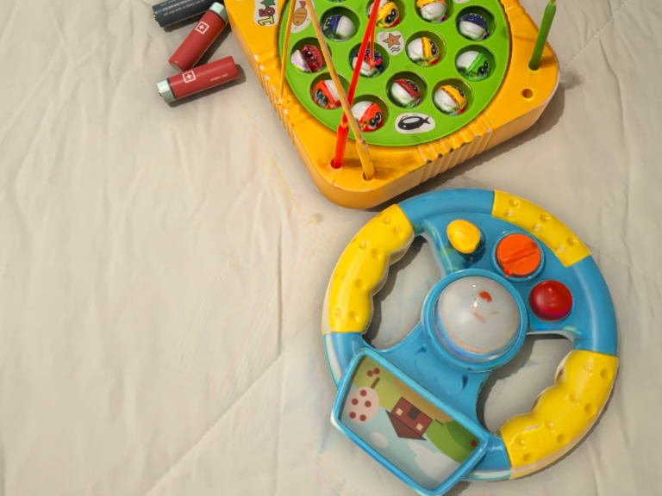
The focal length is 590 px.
The depth of the toy fish at pixel (467,63) minus the depth of the spot at (467,461) comes out to 5.3 cm.
The depth of the red battery at pixel (191,82) minus the depth of the green fishing rod at pixel (551,4) comes out to 6.7 cm.
The depth of the spot at (190,251) minus the depth of the red fishing rod at pixel (365,42) comes out to 13.2 cm.
Measured from the camera, the spot at (652,375) is 33.2 cm away.
The spot at (647,493) has a depth from the camera of 31.7 cm.
The z-distance from the camera to the spot at (214,440) is 32.6 cm.
The spot at (365,102) lies at roughly 34.0 cm from the camera.
